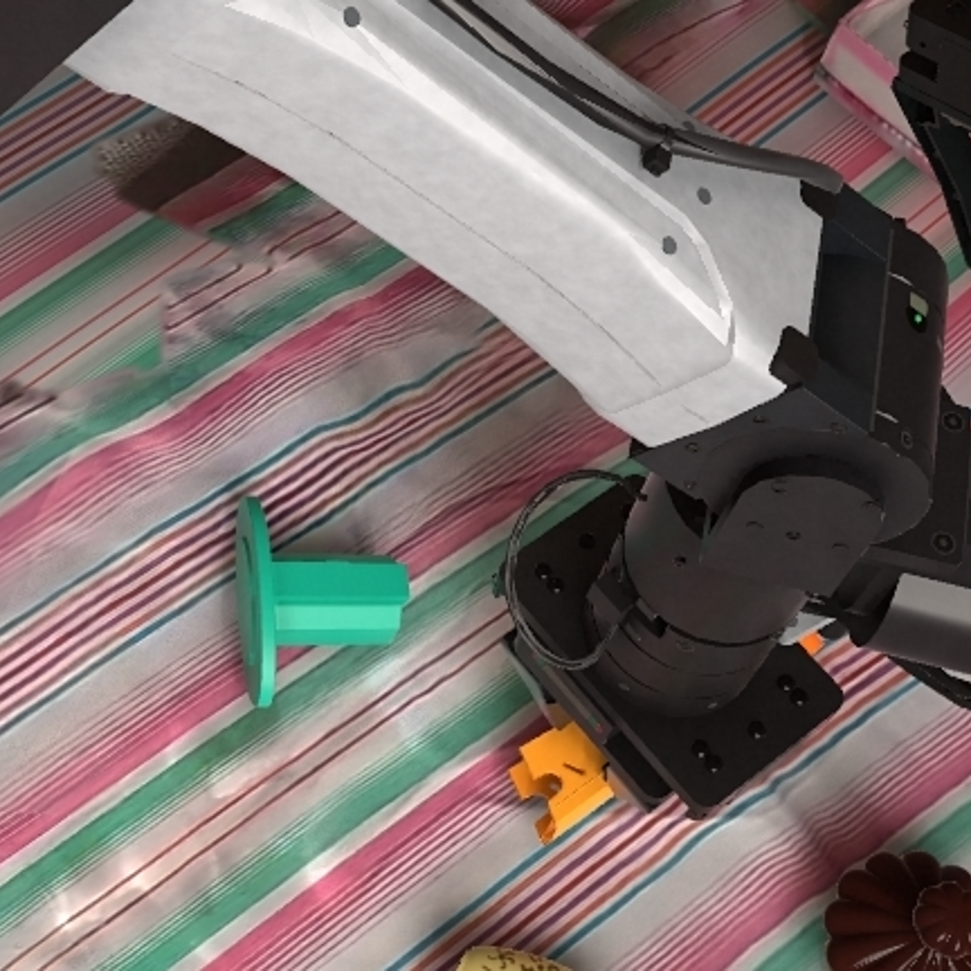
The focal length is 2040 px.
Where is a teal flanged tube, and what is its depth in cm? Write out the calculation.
Position in the image: (293, 585)
Opposite edges: (236, 600), (409, 600)
Size in the image = 409 − 236 = 173 px
Real size ≈ 6.4 cm
Depth = focal length × real size / size in the image = 2040 × 6.4 / 173 = 75.5 cm
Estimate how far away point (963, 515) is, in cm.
53.8
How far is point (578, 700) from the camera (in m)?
0.649
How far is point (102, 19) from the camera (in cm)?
38.9
